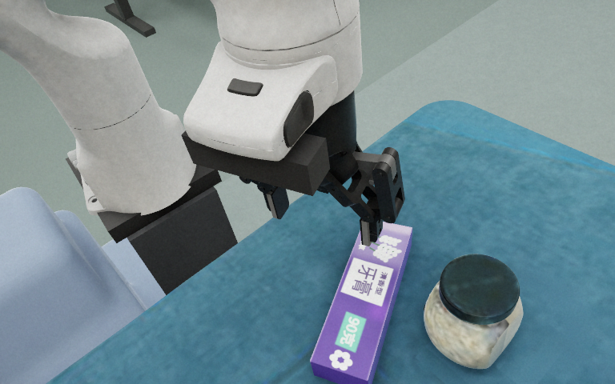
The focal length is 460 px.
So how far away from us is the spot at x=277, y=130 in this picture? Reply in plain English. The distance between the lens and the spot at x=277, y=130 is 24.2 cm.
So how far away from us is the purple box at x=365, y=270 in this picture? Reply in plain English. The distance between the lens and the purple box at x=365, y=270 is 50.1 cm.
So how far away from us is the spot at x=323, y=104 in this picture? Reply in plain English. The distance between the lens and the spot at x=323, y=104 is 27.4 cm.
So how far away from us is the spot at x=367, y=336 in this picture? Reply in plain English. The distance between the lens and the spot at x=367, y=336 is 44.9 cm.
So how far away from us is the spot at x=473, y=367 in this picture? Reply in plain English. The distance between the lens and the spot at x=473, y=367 is 43.4 cm.
